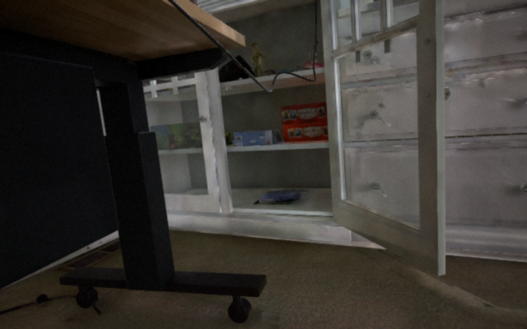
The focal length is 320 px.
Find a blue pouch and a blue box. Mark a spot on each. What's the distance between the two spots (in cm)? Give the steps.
Blue pouch: pixel (275, 197), depth ≈ 152.2 cm
Blue box: pixel (249, 139), depth ≈ 141.0 cm
Offset across the image ≈ 29.6 cm
Depth offset = 152.2 - 141.0 = 11.2 cm
Distance = √(offset across the image² + depth offset²) = √(29.6² + 11.2²) = 31.6 cm
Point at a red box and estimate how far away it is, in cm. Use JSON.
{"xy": [301, 114], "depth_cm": 140.0}
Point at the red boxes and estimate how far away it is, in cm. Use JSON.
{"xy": [322, 132], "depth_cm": 135.4}
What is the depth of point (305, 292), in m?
0.938
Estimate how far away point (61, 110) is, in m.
0.486
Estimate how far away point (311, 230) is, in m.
1.290
